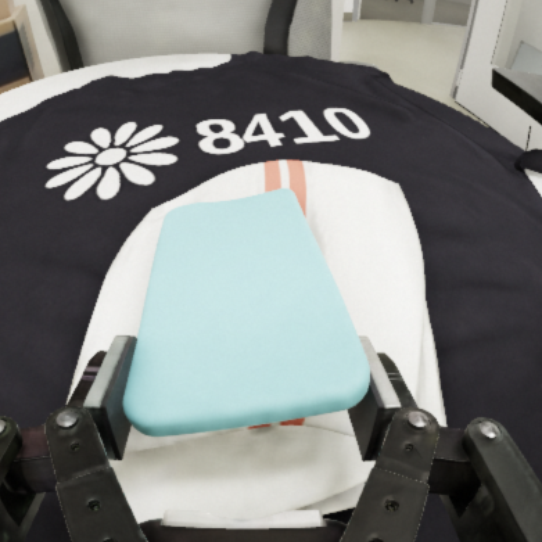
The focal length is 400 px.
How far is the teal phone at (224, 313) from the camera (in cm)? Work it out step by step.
Physical size: about 6.8 cm
Opposite edges: (138, 328), (341, 295)
Size in the image = sqrt((341 - 138)^2 + (328 - 295)^2) = 206 px
Distance = focal length * physical size / size in the image = 400 * 6.8 / 206 = 13.2 cm
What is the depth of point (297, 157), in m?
0.284
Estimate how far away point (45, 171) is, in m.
0.289
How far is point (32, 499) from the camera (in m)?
0.086
